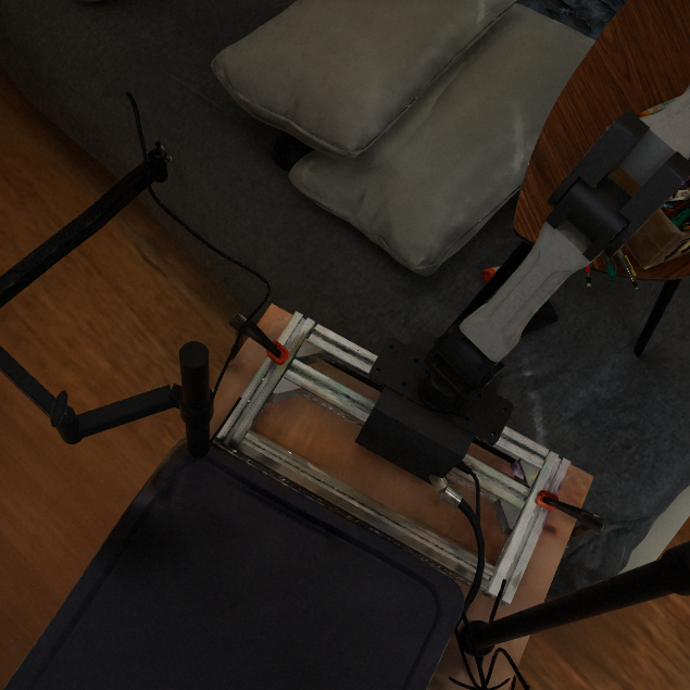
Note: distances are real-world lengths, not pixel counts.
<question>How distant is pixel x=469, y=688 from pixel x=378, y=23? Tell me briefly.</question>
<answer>Just about 1.25 metres.</answer>
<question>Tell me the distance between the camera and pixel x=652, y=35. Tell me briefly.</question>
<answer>Roughly 1.48 metres.</answer>
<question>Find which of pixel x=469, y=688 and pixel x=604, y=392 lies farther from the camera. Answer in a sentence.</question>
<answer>I think pixel x=604, y=392.</answer>
